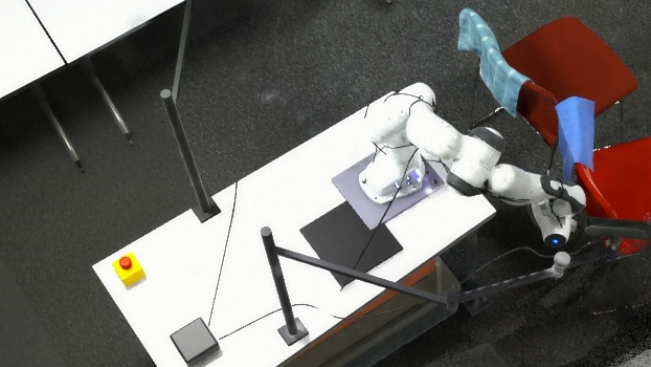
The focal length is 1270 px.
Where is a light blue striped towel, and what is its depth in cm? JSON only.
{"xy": [477, 33], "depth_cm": 452.6}
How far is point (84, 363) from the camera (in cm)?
490.2
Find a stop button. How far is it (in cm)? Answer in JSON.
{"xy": [127, 273], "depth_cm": 414.4}
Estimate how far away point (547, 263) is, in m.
4.921
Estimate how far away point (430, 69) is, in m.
5.391
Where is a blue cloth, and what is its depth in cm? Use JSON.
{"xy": [581, 146], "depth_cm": 428.3}
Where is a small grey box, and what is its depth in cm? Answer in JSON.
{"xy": [195, 337], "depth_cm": 402.7}
